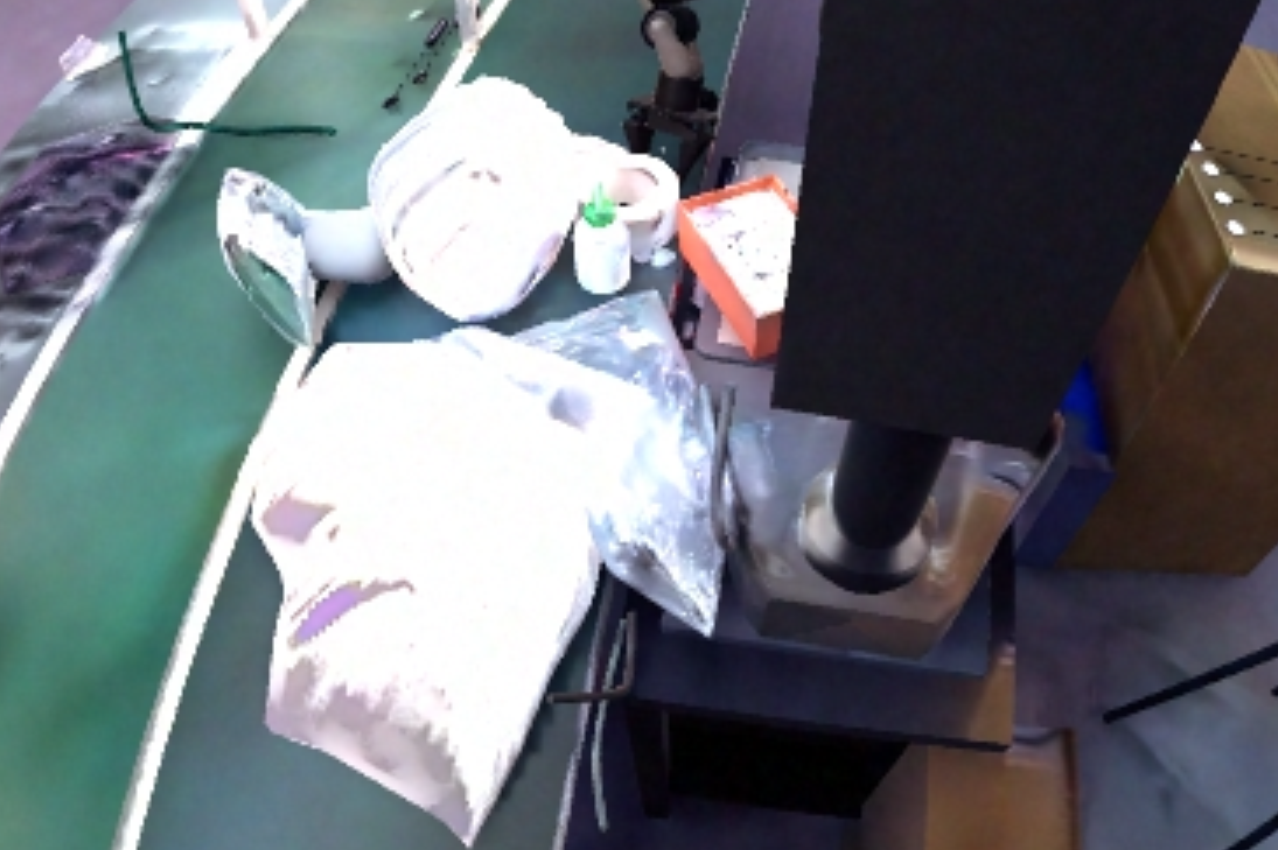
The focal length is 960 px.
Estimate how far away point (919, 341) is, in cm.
52.7
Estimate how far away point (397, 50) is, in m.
1.315
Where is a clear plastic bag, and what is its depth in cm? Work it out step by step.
Location: (660, 470)
Endpoints: (585, 496), (706, 448)
Size in pixels = sqrt((706 - 585)**2 + (496 - 448)**2) = 130 px
True size ~ 13.0 cm
Distance from the camera = focal length * true size / size in pixels = 960 * 13.0 / 130 = 96.0 cm
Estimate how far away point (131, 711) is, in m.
0.794
